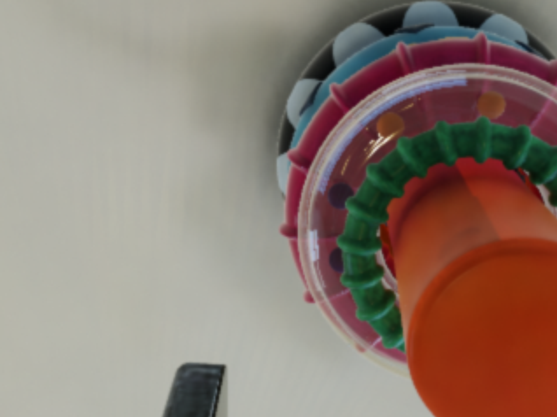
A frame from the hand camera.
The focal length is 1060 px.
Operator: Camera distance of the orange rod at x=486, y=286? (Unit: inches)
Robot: 7.3 inches.
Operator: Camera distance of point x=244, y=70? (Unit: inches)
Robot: 14.6 inches.
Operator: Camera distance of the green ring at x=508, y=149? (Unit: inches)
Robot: 9.5 inches.
